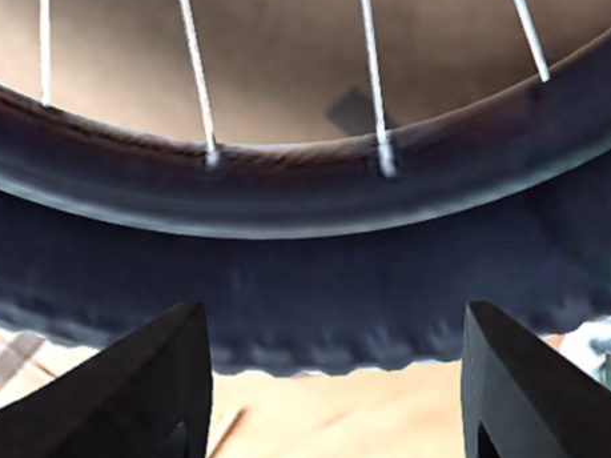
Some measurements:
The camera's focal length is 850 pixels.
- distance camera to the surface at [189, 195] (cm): 22.8
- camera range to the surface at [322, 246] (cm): 23.0
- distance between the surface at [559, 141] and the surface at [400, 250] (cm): 5.1
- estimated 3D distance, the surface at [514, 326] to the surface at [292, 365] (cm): 16.0
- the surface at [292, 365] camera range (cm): 24.2
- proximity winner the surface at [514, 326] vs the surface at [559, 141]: surface at [514, 326]
